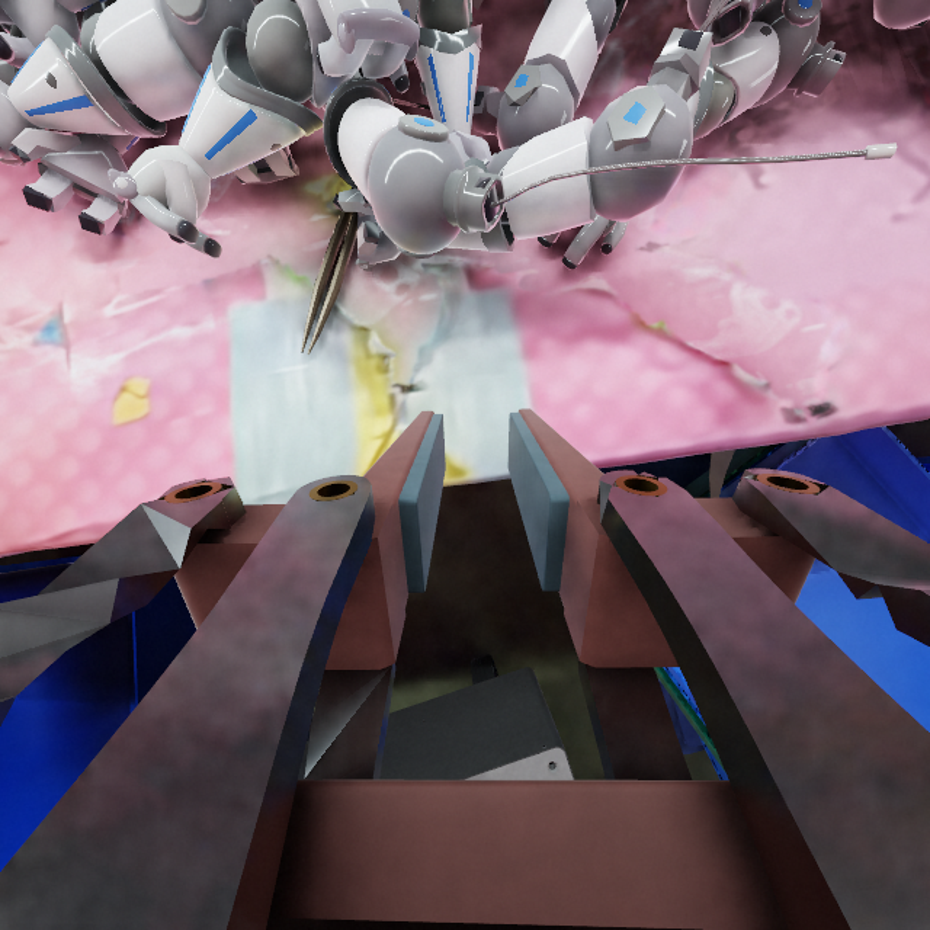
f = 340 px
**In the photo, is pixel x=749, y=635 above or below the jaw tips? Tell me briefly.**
Pixel x=749, y=635 appears below the jaw tips in the photo.

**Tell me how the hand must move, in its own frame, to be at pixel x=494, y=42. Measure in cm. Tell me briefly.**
It's 1.1 cm right, 18.0 cm up and 15.2 cm forward.

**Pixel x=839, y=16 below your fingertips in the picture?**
Nope.

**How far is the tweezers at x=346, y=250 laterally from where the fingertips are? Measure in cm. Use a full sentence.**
Compared with the fingertips, the tweezers at x=346, y=250 sits off to the side by 6.3 cm left.

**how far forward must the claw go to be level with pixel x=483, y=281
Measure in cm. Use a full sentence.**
The fingertips would draw even with pixel x=483, y=281 after a forward move of 8.8 cm.

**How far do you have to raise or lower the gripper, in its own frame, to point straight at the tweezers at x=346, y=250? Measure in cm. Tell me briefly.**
The gripper should go 7.1 cm up.

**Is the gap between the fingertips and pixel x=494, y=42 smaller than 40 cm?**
yep

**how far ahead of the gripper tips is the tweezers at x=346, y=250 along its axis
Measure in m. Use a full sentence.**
The approach depth from the fingertips to the tweezers at x=346, y=250 is about 0.089 m.

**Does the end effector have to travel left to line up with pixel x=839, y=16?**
nope

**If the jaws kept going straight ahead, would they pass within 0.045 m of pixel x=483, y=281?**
nope

